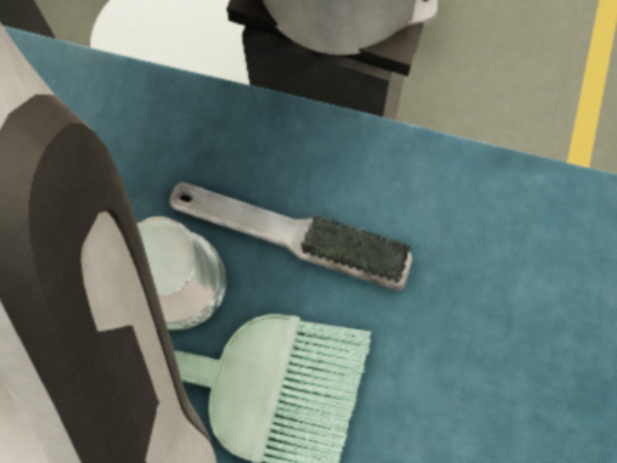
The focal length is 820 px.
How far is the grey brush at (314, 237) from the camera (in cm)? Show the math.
True size: about 20.9 cm
Endpoints: (172, 190), (408, 269)
Size in pixels = sqrt((408 - 172)^2 + (269 - 190)^2) = 249 px
Distance = focal length * true size / size in pixels = 820 * 20.9 / 249 = 68.8 cm
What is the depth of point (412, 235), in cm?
70.9
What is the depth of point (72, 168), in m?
0.23
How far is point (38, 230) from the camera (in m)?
0.21
